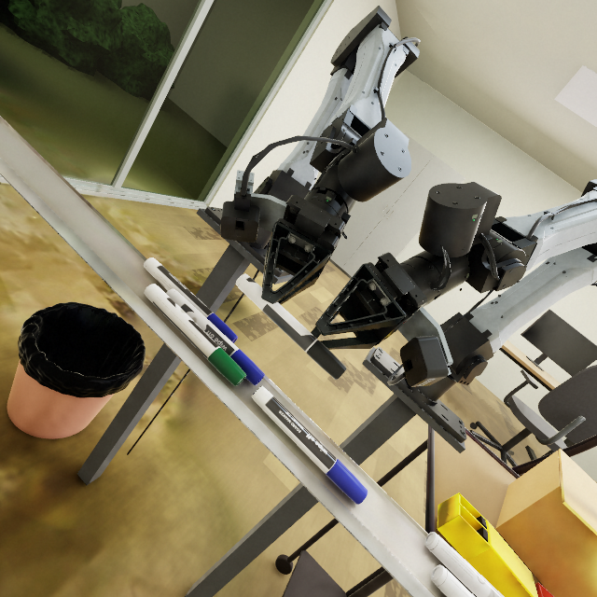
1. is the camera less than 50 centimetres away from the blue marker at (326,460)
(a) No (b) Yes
(b) Yes
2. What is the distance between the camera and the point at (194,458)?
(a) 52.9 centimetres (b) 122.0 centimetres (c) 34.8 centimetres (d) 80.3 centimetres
(b) 122.0 centimetres
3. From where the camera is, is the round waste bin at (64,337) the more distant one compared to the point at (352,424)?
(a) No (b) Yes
(a) No
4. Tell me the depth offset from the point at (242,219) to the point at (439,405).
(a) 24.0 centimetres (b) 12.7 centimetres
(a) 24.0 centimetres
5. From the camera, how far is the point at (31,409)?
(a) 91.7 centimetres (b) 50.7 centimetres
(a) 91.7 centimetres
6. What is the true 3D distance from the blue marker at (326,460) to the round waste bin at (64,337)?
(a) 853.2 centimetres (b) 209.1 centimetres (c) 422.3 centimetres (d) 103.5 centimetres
(d) 103.5 centimetres
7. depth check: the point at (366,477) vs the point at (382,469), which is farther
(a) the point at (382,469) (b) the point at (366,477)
(a) the point at (382,469)
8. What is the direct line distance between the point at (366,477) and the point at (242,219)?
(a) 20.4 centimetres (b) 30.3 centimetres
(b) 30.3 centimetres
